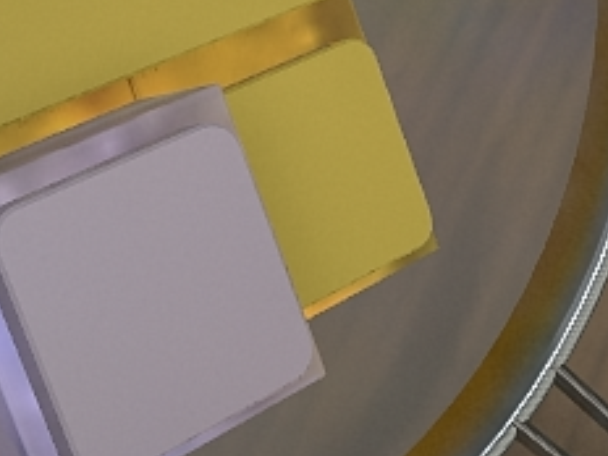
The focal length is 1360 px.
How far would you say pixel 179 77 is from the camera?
153 mm

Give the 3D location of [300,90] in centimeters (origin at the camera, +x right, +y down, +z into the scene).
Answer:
(-0.1, -1.6, 15.6)

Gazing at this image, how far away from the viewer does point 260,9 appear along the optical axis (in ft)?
0.503

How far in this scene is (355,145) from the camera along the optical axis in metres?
0.160

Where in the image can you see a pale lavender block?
[72,391]

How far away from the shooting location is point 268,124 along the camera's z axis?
0.154 meters

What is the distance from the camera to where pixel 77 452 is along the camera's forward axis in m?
0.120

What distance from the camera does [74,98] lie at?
0.142 m

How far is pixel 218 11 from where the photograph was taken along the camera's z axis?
0.493 ft

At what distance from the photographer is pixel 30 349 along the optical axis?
0.119 m
